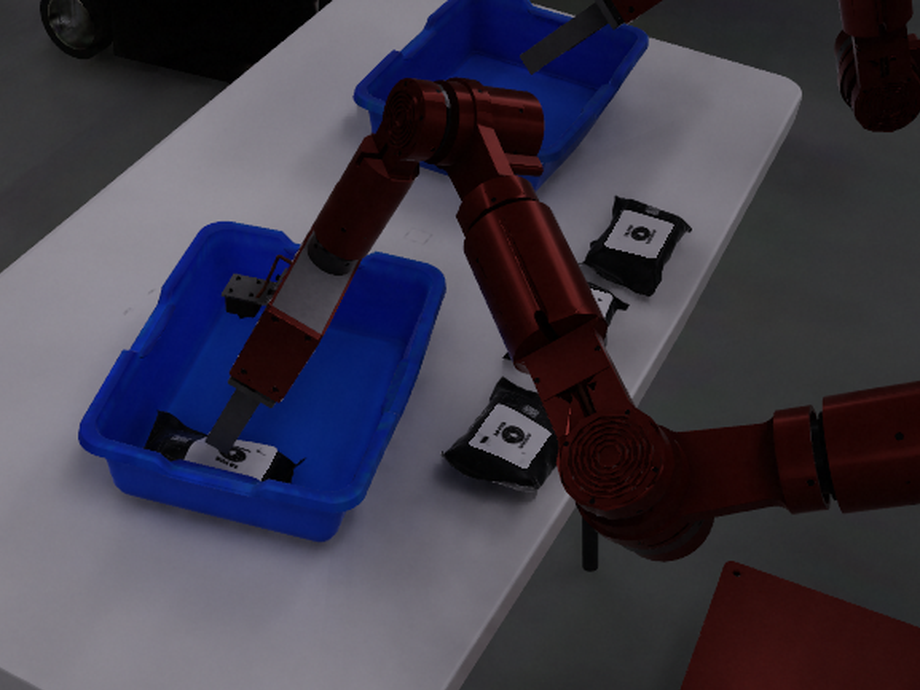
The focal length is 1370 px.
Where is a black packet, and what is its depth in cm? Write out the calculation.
Pixel: (617, 257)
Edge pixels: (607, 228), (667, 261)
Size in pixels = √((667 − 607)² + (261 − 228)²) = 68 px
Real size ≈ 7.1 cm
Distance = focal length × real size ÷ size in pixels = 1370 × 7.1 ÷ 68 = 143.0 cm
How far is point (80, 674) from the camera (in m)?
1.020
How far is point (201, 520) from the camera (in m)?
1.134
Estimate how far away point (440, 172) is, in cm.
150.2
